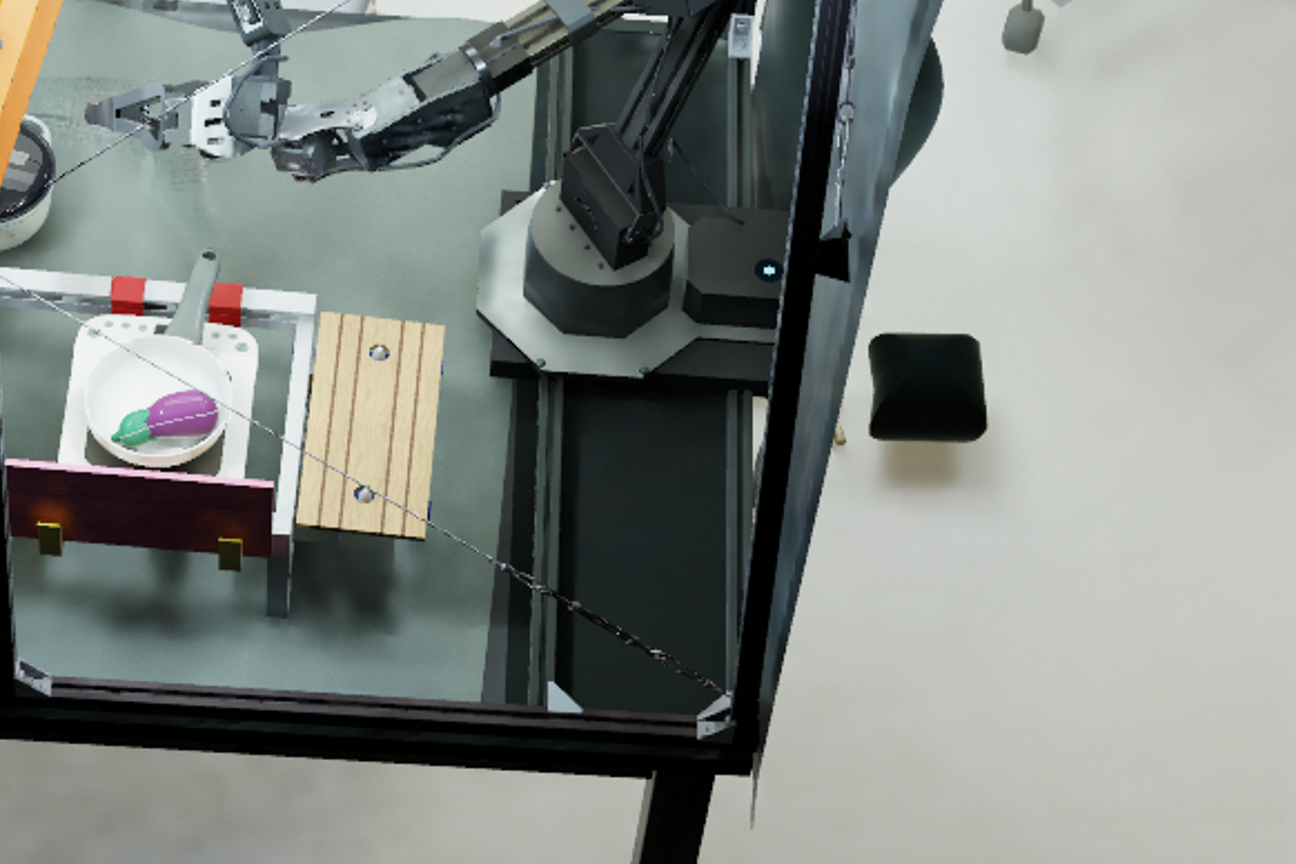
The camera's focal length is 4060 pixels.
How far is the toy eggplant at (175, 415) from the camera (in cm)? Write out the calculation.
True size ~ 7.9 cm
Edge pixels: (120, 424), (218, 409)
Apparent size = sqrt((218 - 120)**2 + (424 - 409)**2) = 99 px
Distance = focal length * true size / apparent size = 4060 * 7.9 / 99 = 324.0 cm
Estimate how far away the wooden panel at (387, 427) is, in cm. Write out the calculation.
True size ~ 10.4 cm
Edge pixels: (307, 419), (433, 433)
Apparent size = sqrt((433 - 307)**2 + (433 - 419)**2) = 127 px
Distance = focal length * true size / apparent size = 4060 * 10.4 / 127 = 332.5 cm
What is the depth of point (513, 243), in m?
3.536
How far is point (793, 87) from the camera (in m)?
3.486
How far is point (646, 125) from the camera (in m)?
3.358
